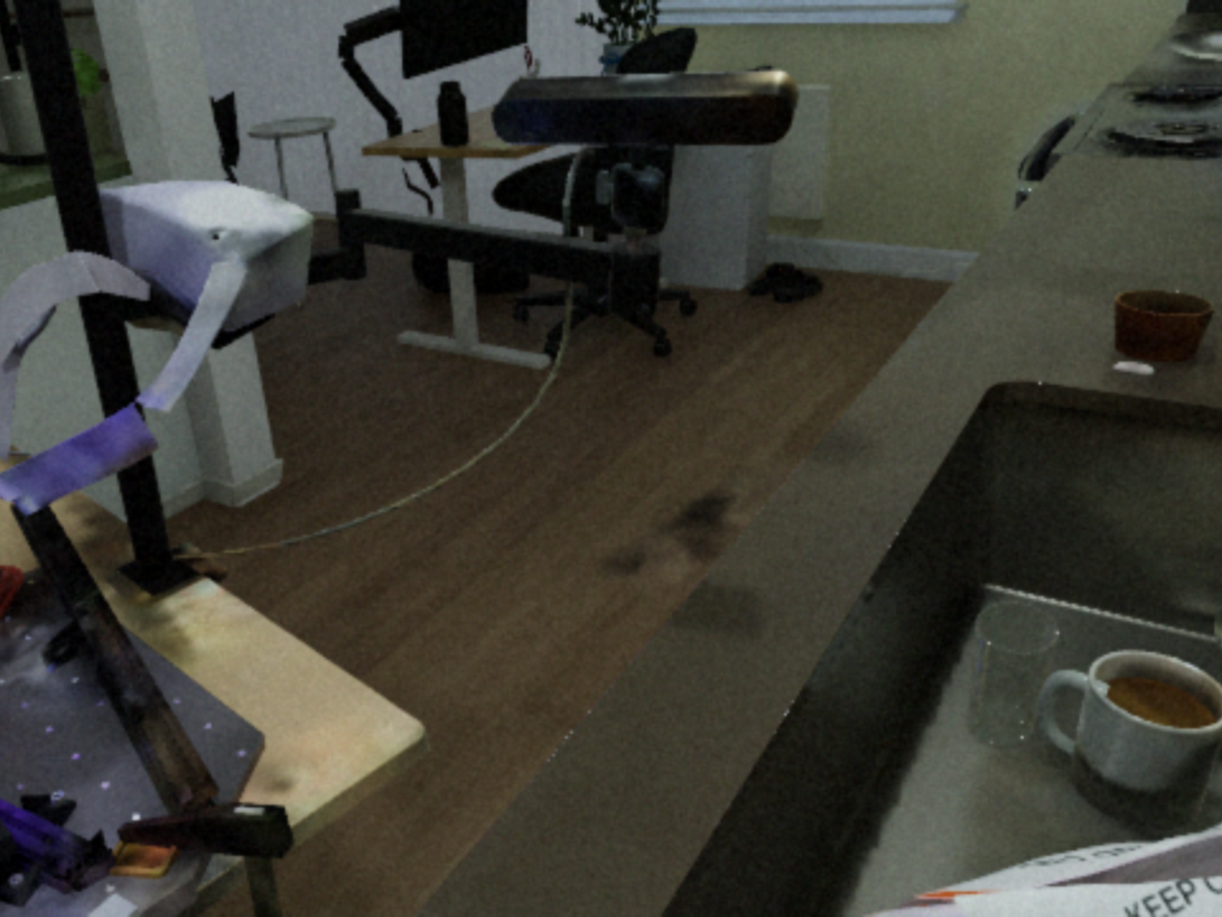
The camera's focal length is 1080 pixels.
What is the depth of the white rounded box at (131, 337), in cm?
81.0
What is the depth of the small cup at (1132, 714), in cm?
80.7
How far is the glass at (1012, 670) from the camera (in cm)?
85.9
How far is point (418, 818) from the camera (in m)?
1.784
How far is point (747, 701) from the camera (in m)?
0.602
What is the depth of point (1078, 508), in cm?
98.5
